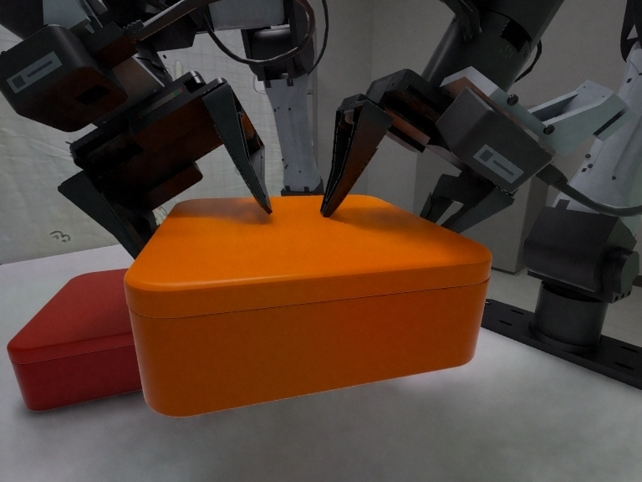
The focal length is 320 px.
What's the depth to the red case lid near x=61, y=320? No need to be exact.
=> 31 centimeters
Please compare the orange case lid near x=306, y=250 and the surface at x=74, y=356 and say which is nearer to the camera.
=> the orange case lid near x=306, y=250
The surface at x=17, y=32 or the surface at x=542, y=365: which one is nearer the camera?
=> the surface at x=17, y=32
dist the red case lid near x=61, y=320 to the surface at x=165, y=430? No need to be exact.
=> 15 centimeters
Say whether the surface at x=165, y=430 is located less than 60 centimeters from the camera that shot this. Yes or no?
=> yes
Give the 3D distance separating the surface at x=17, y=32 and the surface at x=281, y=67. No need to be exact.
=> 35 centimeters
